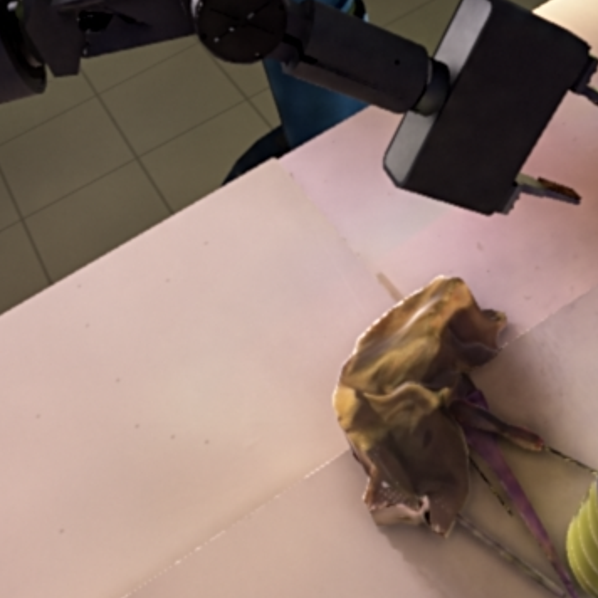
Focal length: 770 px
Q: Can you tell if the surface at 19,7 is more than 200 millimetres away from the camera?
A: yes
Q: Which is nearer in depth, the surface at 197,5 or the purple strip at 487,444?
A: the surface at 197,5
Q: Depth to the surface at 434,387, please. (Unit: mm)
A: 582 millimetres
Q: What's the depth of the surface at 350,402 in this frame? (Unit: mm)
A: 568 millimetres
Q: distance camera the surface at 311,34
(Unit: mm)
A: 469 millimetres
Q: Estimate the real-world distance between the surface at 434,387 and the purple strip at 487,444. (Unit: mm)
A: 59 millimetres
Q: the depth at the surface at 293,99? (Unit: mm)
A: 1128 millimetres
